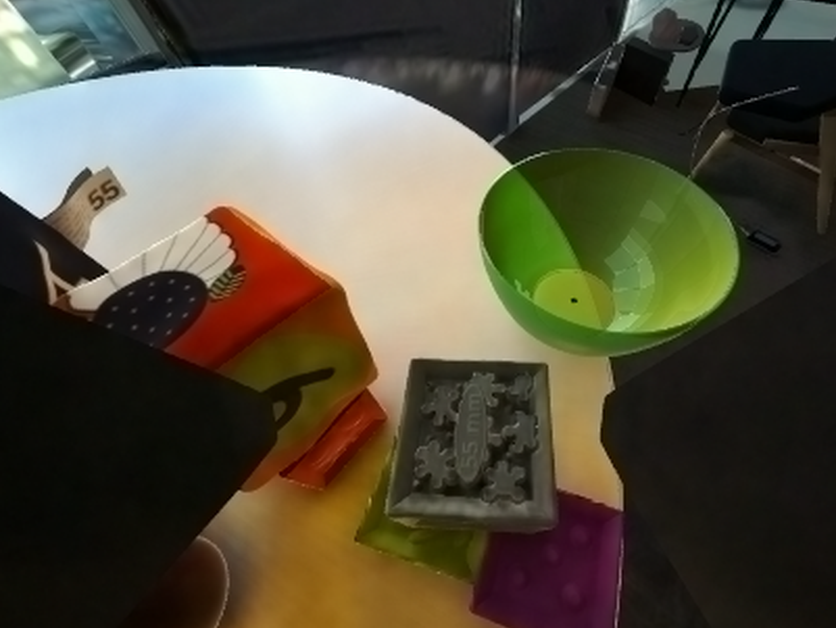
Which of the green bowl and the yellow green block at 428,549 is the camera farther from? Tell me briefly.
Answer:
Farther: the green bowl
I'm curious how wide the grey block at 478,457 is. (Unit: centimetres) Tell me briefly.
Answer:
About 5.3 cm across.
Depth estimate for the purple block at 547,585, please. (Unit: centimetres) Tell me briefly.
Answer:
Maybe 15.1 cm.
